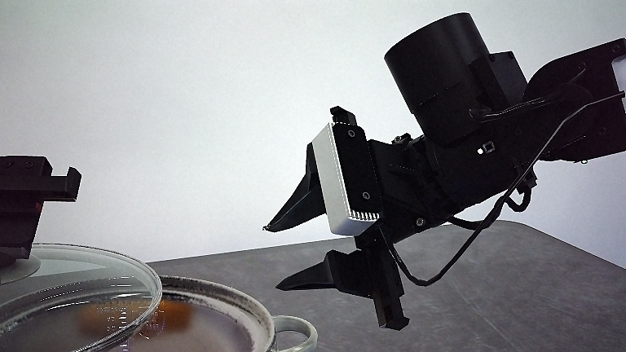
Seen from the camera, pixel [289, 62] lies at a depth of 118.5 cm.
Of pixel [365, 41] and pixel [605, 124], the more distant from the viewpoint is pixel [365, 41].
Of pixel [495, 168] and pixel [297, 126], the one with the larger depth is pixel [297, 126].
Straight-line distance, pixel [365, 41] to pixel [256, 214]: 30.8 cm.
